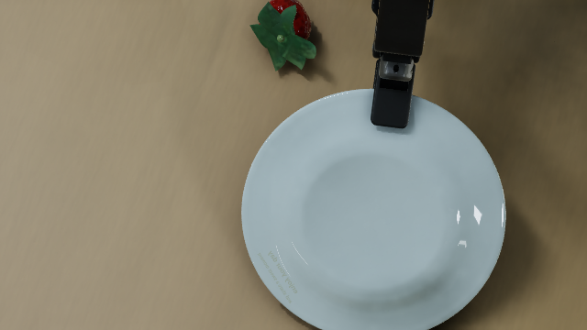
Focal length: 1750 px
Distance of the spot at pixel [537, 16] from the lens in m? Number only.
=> 1.122
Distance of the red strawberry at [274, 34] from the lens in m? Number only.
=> 1.097
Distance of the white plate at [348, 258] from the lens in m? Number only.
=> 1.033
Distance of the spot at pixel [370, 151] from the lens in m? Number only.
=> 1.012
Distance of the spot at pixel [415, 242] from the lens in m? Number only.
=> 1.026
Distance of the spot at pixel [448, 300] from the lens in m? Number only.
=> 1.041
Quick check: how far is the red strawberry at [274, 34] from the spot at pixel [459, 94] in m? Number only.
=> 0.123
